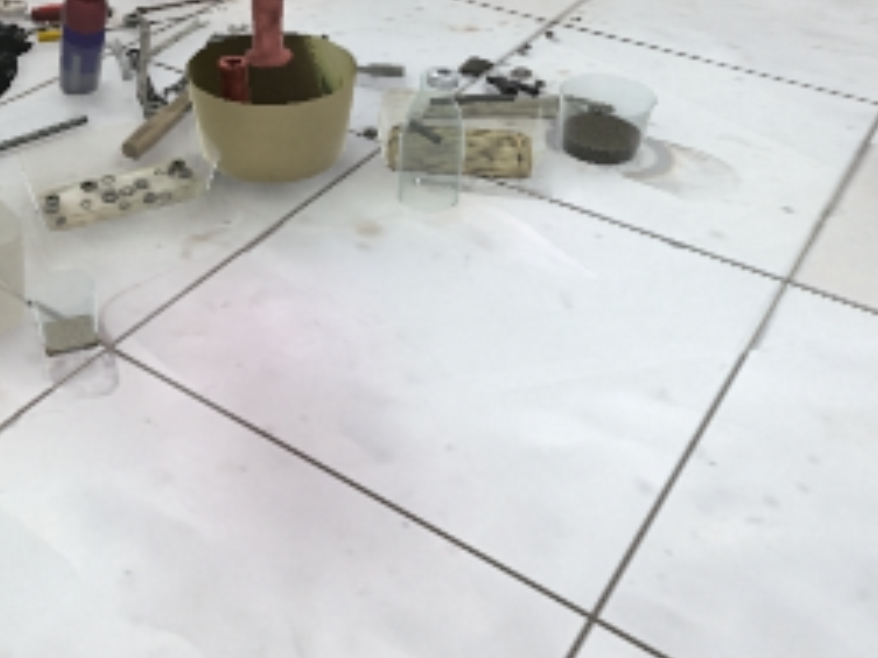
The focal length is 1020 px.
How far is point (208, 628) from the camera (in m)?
0.56
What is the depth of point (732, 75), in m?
1.15
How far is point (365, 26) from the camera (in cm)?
127.6
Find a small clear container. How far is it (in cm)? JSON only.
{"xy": [75, 313], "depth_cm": 73.8}
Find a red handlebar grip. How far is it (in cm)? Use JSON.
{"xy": [267, 29], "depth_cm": 89.4}
